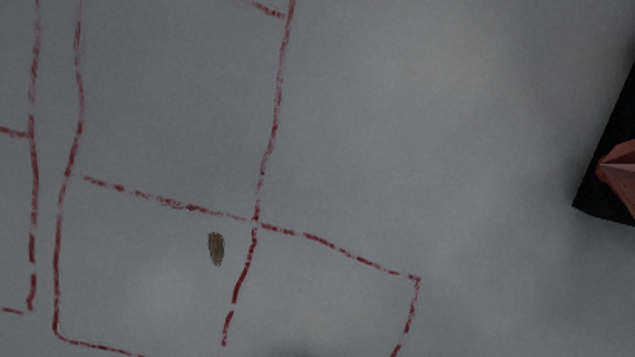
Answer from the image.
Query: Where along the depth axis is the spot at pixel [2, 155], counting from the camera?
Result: ~21 cm
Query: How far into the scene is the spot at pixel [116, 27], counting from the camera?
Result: ~18 cm
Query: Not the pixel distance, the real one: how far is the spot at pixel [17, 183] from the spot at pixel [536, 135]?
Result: ~26 cm
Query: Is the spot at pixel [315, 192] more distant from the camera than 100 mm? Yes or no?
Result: yes
